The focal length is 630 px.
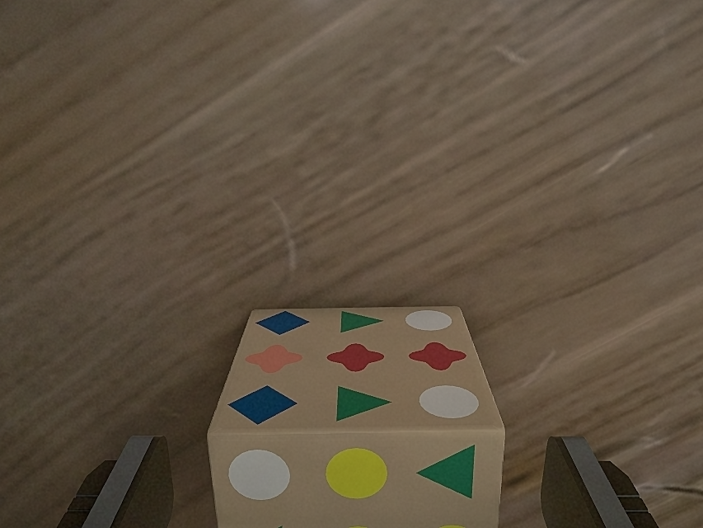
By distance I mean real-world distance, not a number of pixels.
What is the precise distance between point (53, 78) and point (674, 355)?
176 millimetres

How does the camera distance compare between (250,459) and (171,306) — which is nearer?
(250,459)

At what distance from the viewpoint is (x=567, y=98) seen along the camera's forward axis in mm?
151

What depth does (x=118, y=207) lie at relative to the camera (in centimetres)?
16.1

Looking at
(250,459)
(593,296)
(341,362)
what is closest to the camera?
(250,459)

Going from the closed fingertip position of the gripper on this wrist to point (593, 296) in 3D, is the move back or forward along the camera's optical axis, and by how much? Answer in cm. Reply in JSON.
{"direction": "forward", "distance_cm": 1.9}

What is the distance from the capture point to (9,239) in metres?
0.164

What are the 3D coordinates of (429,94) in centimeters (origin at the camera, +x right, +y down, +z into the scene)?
(1.9, -4.0, 15.1)

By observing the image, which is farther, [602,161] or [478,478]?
[602,161]

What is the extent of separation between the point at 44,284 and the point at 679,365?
0.574 feet

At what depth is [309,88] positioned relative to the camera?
151 mm

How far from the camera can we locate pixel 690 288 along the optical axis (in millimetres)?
168

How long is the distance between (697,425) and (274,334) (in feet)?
0.414

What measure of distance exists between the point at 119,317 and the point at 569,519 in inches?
4.79

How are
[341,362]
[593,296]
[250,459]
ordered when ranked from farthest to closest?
[593,296]
[341,362]
[250,459]

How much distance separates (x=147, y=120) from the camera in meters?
0.154

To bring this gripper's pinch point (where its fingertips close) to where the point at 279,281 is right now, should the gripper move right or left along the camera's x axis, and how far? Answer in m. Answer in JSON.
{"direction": "left", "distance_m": 0.020}

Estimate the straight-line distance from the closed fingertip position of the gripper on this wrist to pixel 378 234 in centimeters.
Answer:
5.4

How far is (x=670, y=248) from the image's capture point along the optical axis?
6.47 inches

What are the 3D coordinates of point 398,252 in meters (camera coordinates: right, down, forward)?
(0.012, -0.003, 0.165)

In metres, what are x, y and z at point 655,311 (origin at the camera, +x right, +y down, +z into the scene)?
(0.082, 0.013, 0.171)

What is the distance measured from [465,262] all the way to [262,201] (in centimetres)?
5.5

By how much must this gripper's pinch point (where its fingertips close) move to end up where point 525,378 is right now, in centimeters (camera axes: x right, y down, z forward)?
(4.8, -1.2, 2.8)

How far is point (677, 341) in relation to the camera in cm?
17.4

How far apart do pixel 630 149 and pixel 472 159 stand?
1.53 inches

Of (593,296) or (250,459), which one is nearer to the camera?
(250,459)

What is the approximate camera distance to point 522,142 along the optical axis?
0.155m
